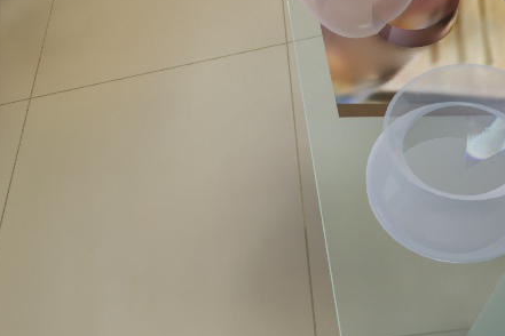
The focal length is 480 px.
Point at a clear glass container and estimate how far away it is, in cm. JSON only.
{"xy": [459, 183], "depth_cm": 31.3}
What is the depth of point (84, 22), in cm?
115.3
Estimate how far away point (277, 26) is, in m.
1.008
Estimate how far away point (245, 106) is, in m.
0.926
